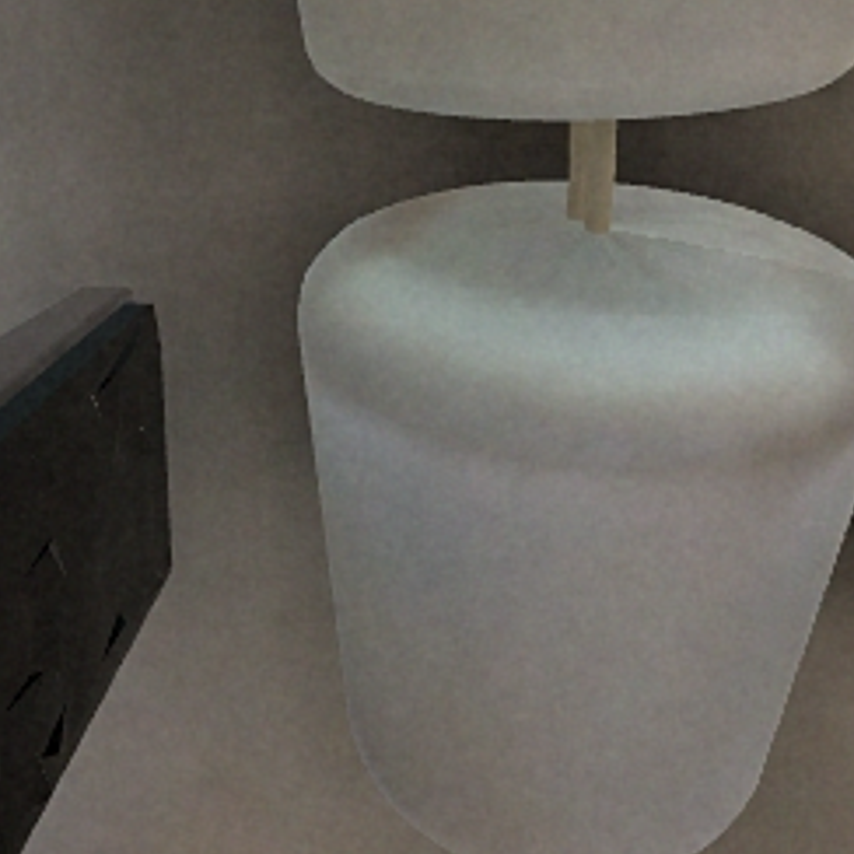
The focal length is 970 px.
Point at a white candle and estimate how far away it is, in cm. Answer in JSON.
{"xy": [537, 715], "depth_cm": 5.7}
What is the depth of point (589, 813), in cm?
6.1
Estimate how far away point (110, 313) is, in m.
0.071
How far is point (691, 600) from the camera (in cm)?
5.2
